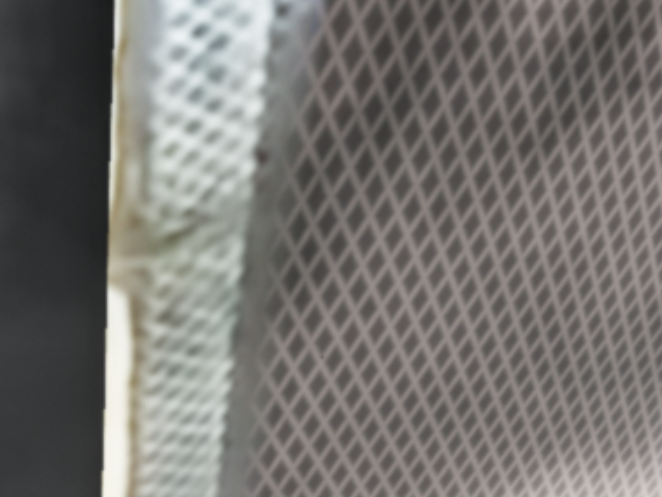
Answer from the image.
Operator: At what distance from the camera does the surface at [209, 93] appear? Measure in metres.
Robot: Somewhere near 0.11 m.
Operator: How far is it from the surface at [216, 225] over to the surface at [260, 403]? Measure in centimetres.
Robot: roughly 3 cm
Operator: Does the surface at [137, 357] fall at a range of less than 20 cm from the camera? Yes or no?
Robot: yes
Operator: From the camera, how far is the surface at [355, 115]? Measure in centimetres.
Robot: 12 cm.
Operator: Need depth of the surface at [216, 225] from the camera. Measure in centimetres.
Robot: Close to 11 cm.
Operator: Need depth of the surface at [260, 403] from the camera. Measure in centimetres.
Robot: 13 cm from the camera.
